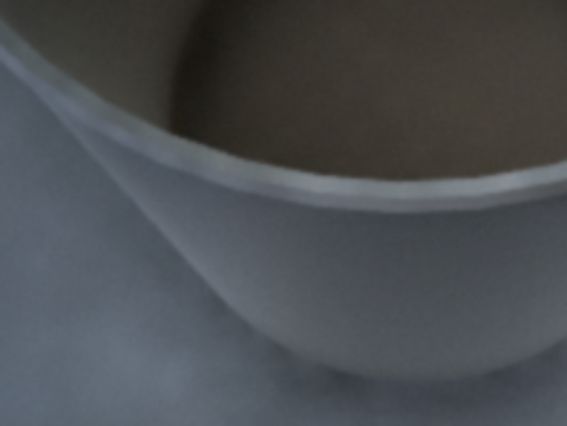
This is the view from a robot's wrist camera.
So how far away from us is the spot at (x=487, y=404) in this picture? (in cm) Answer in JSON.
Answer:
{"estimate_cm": 20.2}
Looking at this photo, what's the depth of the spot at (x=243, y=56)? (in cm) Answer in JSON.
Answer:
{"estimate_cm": 20.9}
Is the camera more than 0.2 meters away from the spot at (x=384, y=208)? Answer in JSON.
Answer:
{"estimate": false}
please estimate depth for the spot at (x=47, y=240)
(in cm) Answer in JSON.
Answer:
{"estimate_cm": 21.1}
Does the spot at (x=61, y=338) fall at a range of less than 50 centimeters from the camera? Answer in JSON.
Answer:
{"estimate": true}
